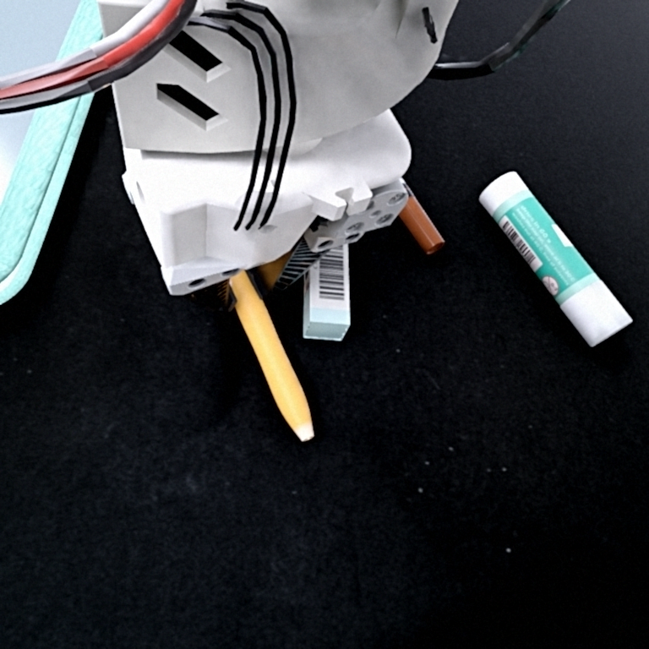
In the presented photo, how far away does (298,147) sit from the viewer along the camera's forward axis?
0.140m

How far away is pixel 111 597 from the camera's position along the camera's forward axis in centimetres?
18.3

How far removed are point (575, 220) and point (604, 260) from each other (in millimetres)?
24

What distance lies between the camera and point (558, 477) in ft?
0.751

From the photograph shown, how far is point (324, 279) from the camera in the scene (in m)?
0.229

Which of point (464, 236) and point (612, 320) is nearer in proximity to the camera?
point (612, 320)

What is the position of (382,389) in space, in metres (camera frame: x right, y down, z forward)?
(0.022, 0.025, 0.230)

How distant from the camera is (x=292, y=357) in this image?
229 millimetres

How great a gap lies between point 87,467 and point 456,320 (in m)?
0.151

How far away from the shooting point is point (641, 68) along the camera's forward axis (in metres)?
0.351

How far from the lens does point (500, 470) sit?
226mm

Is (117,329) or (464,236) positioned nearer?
(117,329)

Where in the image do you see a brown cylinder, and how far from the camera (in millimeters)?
(411,210), 258 millimeters

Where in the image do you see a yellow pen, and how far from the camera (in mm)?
[272, 361], 215 mm

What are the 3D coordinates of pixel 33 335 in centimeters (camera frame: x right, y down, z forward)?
(-10.3, 0.4, 21.3)

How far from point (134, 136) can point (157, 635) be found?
0.472 ft

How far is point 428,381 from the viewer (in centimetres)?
23.6

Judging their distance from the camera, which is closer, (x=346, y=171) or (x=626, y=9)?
(x=346, y=171)

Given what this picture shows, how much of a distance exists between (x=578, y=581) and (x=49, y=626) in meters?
0.174
